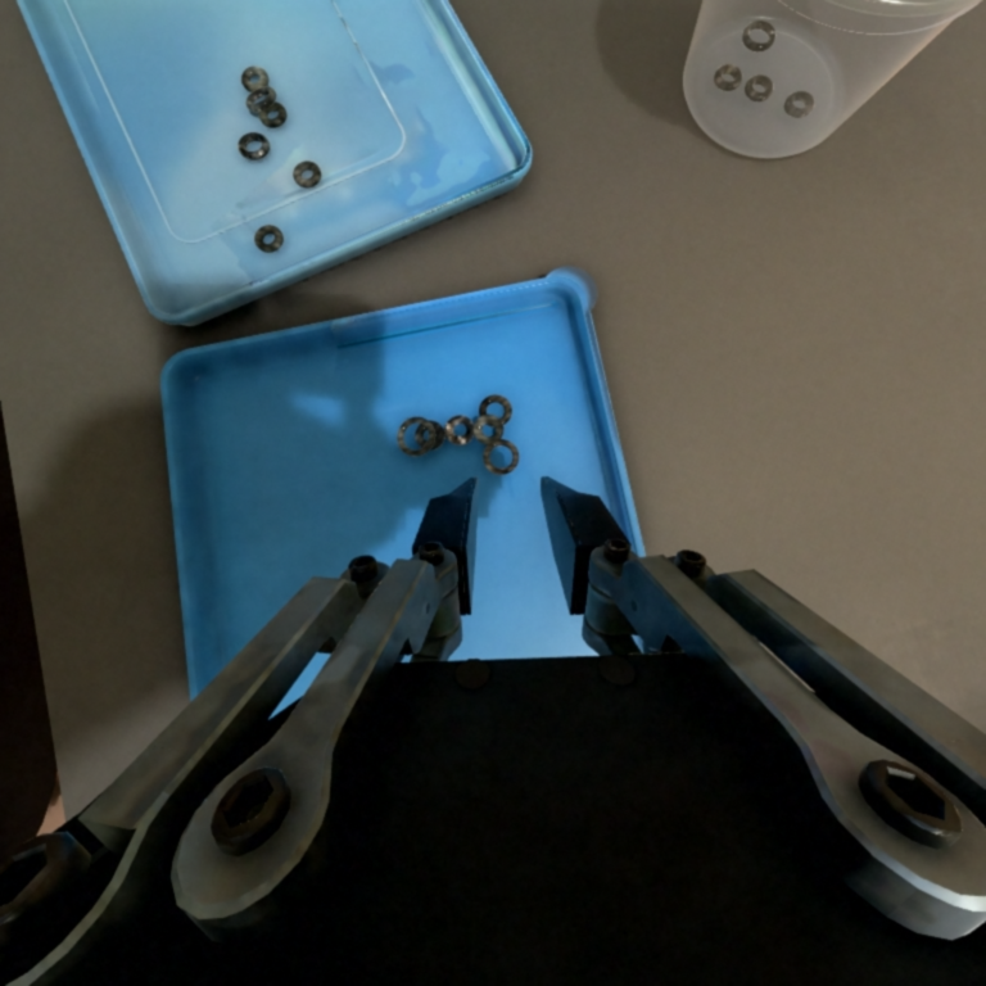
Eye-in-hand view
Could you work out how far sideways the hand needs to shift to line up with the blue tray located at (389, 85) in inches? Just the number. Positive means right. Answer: -2.5
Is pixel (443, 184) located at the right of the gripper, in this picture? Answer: no
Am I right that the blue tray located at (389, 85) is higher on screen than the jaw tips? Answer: yes
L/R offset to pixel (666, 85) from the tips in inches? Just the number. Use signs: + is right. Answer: 3.5
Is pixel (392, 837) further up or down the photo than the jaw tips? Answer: down
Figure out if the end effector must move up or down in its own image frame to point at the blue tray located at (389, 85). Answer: up
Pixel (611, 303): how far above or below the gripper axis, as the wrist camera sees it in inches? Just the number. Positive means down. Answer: -2.7
